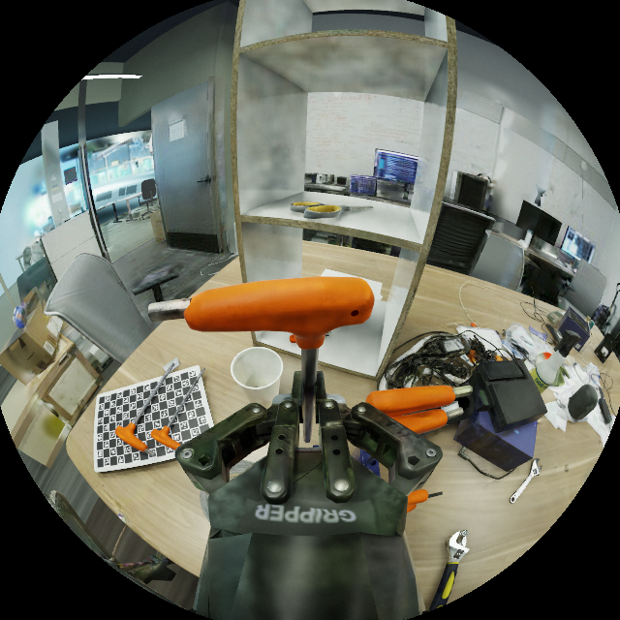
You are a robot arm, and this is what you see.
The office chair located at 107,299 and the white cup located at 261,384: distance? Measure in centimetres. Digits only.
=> 66.8
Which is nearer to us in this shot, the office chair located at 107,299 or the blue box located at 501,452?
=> blue box
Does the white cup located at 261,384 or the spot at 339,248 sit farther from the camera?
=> spot at 339,248
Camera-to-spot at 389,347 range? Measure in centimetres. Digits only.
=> 39.4
